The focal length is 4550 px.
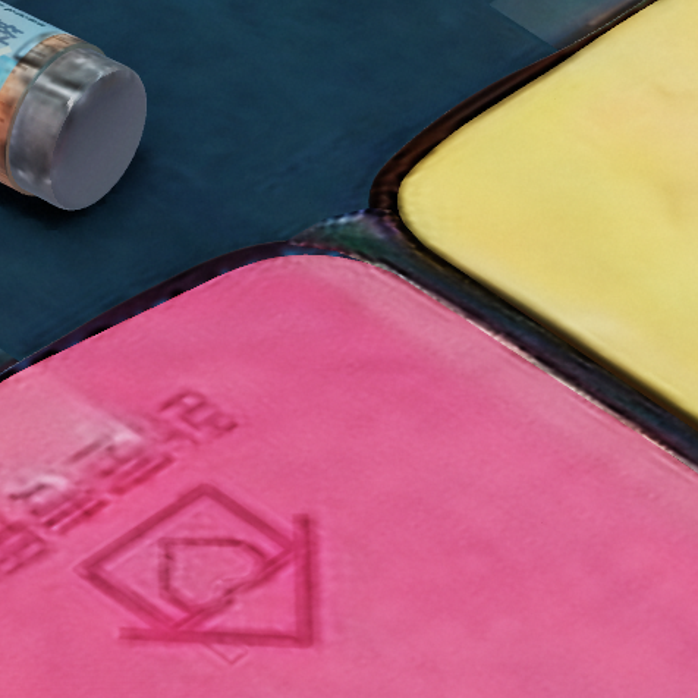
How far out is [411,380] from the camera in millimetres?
1417

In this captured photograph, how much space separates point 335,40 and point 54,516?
0.827 ft

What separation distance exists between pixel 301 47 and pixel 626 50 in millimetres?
110

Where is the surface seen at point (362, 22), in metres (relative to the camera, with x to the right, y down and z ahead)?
(0.005, -0.112, 1.557)

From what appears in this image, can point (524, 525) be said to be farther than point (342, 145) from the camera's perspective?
No

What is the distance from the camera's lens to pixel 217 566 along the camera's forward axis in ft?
4.444

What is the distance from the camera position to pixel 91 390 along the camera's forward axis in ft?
4.632

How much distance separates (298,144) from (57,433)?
0.531 ft

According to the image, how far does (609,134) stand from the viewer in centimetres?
150.8

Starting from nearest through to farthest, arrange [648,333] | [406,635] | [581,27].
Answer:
[406,635]
[648,333]
[581,27]

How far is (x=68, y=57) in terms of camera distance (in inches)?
57.36

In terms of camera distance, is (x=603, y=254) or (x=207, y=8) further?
(x=207, y=8)

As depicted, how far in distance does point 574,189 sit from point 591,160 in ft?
0.054

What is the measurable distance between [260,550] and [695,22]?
0.297 meters

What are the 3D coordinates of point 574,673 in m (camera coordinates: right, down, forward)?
(0.065, 0.094, 1.323)

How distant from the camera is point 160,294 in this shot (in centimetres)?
144.6

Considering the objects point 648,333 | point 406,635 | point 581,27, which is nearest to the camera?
point 406,635

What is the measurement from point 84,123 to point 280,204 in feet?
0.243

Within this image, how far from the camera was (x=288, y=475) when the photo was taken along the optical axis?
1384 millimetres

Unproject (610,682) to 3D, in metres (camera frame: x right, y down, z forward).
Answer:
(0.076, 0.097, 1.320)

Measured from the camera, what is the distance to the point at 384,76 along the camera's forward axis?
1.535 m

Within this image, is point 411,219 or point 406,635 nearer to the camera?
point 406,635

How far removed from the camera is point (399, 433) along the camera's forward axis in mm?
1399
